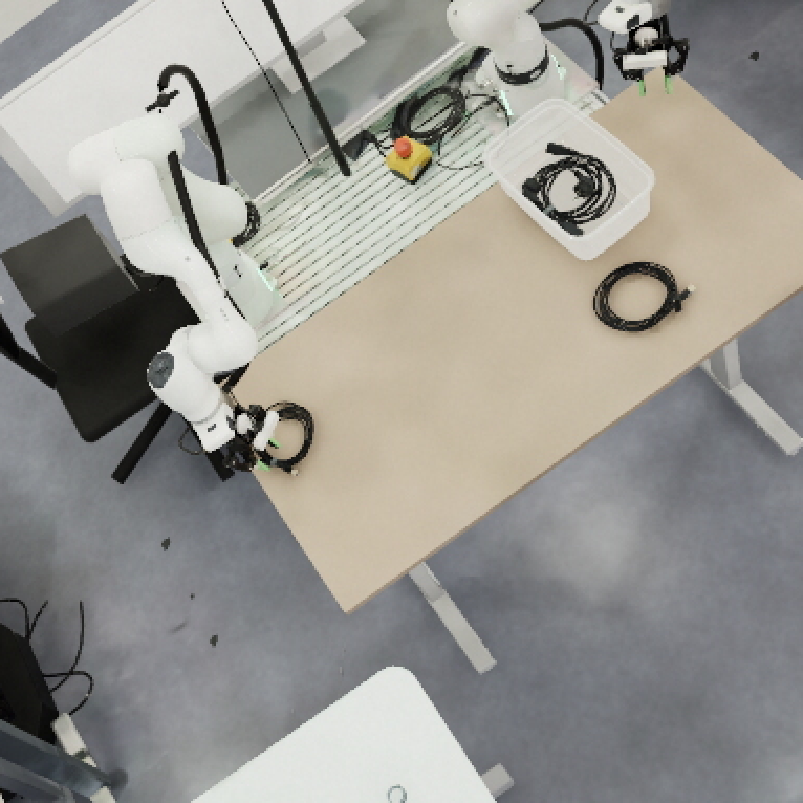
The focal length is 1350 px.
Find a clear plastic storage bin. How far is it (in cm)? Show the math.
Pixel: (533, 126)
Edges: (517, 119), (628, 230)
Span in pixels = √((628 − 517)² + (230 − 119)²) = 157 px
Physical span ≈ 33.0 cm
Depth = focal length × physical span / span in pixels = 1350 × 33.0 / 157 = 283.8 cm
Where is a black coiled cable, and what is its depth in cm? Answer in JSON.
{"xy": [531, 185], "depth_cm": 276.6}
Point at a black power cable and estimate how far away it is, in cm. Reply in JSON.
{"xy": [590, 193], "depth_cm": 275.5}
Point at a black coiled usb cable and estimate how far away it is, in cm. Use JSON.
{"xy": [267, 456], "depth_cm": 276.3}
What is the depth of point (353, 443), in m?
2.717
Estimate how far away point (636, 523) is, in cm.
334.8
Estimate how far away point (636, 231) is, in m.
2.703
